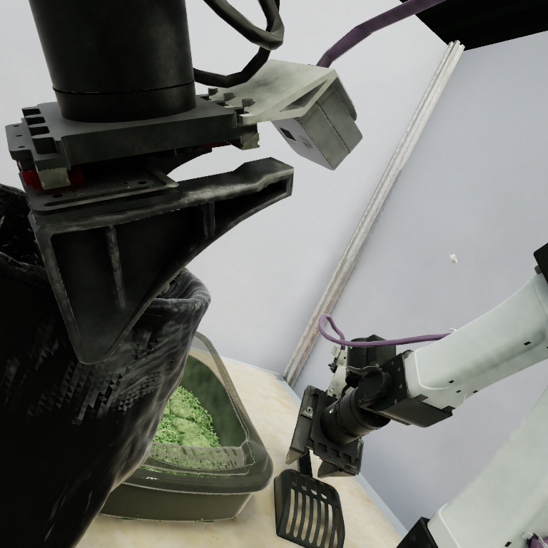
lens-to-slotted litter scoop located at (280, 483) distance - 59.6 cm
pixel (402, 155) vs the litter box located at (172, 490) farther - pixel (402, 155)
pixel (544, 43) depth estimate - 87.7 cm
distance from camera to pixel (66, 365) - 21.4 cm
z offset pixel (179, 542) from pixel (414, 536) - 7.6 cm
measured depth of pixel (123, 63) - 15.2 cm
